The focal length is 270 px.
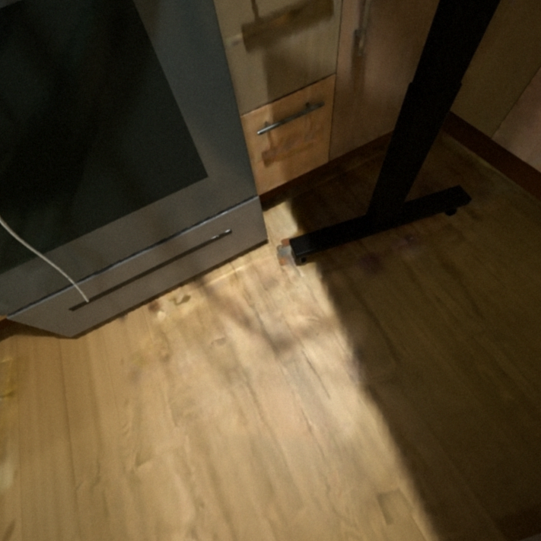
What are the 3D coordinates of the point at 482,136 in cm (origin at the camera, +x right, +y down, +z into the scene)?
(78.0, -49.4, 102.4)

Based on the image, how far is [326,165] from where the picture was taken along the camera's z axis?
3.624 feet

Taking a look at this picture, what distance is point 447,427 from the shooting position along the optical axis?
70.6 cm

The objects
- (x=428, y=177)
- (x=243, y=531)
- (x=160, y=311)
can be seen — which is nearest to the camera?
(x=243, y=531)

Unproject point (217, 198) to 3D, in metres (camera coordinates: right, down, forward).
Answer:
(-0.142, -0.189, 0.716)

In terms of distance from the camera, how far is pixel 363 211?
102.3 centimetres

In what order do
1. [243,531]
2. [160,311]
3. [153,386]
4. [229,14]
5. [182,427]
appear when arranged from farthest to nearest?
[160,311]
[153,386]
[182,427]
[243,531]
[229,14]

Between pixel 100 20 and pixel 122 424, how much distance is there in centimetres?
92.4

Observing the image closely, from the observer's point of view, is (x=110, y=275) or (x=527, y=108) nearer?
(x=110, y=275)

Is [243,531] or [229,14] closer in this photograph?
[229,14]

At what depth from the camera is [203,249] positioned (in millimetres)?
855

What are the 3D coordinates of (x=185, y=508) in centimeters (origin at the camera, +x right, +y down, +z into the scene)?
(-21.8, 60.4, 68.9)

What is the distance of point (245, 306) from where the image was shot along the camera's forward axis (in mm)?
910

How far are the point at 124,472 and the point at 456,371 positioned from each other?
94.6 cm

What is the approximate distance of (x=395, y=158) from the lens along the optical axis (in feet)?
2.117

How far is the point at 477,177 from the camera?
102.9 cm

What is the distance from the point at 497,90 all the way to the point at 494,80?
0.030 meters

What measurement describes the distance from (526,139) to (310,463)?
113.1 centimetres

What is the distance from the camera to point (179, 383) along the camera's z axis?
0.825 m

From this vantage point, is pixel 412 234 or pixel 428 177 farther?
pixel 428 177

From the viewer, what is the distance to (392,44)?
2.392ft

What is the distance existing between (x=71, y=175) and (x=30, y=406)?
0.801m

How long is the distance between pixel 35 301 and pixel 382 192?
0.979 m
